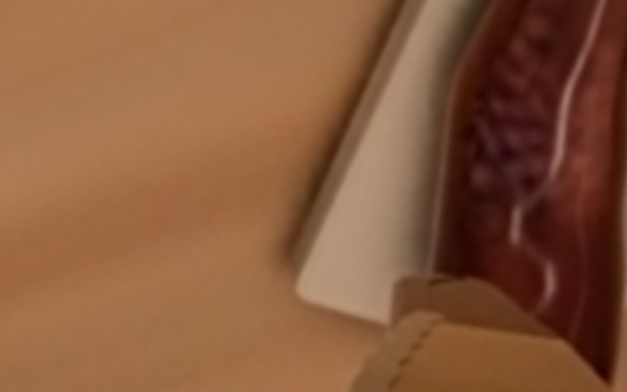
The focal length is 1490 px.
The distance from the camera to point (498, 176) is 12 inches.
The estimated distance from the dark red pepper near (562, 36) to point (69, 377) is 7 inches.
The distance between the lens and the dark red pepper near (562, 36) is 11 inches.
